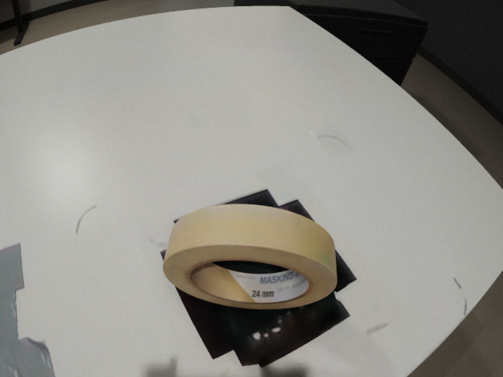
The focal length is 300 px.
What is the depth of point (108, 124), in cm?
32.2
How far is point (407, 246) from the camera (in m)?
0.294
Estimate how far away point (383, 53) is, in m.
1.237
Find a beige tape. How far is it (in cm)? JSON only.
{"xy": [299, 237], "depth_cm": 15.2}
